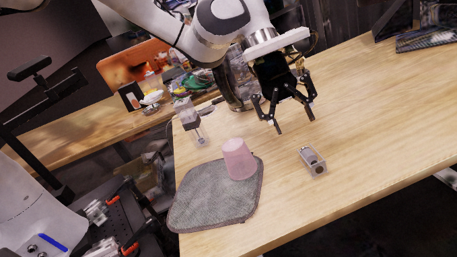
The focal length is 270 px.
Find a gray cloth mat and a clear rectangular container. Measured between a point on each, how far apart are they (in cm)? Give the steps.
Gray cloth mat: at (215, 190), depth ≈ 64.8 cm
Clear rectangular container: at (186, 114), depth ≈ 76.9 cm
Offset across the image ≈ 21.8 cm
Depth offset = 76.9 - 64.8 = 12.1 cm
Total distance = sqrt(offset across the image^2 + depth offset^2) = sqrt(21.8^2 + 12.1^2) = 24.9 cm
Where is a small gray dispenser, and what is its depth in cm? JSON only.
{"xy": [314, 169], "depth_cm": 56.1}
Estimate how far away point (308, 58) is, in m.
1.13
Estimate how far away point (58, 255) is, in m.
0.63
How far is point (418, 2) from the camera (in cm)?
135.5
